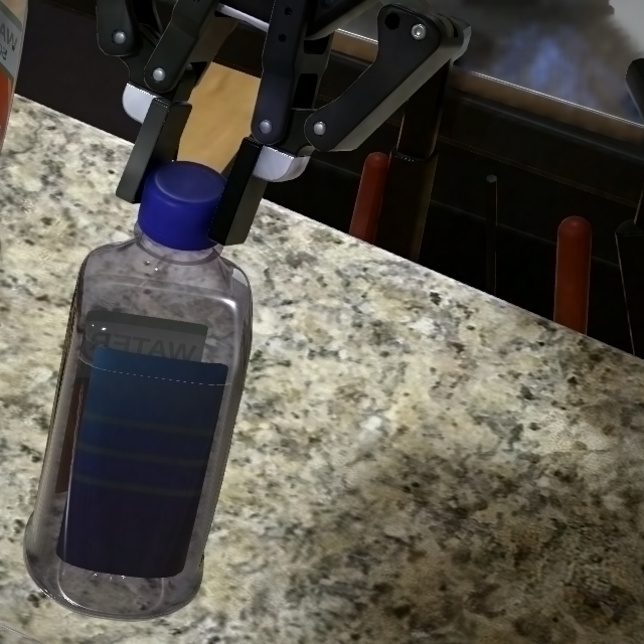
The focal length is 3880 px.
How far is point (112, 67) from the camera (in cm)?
213.8
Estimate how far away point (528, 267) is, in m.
2.786
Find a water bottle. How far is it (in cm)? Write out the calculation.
Position in the image: (128, 550)
Endpoints: (53, 405), (231, 442)
Span in the image = √((231 − 53)² + (442 − 405)²) = 182 px
Actual span ≈ 6.4 cm
Depth = focal length × actual span / span in the image = 3880 × 6.4 / 182 = 136.4 cm
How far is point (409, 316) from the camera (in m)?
1.824
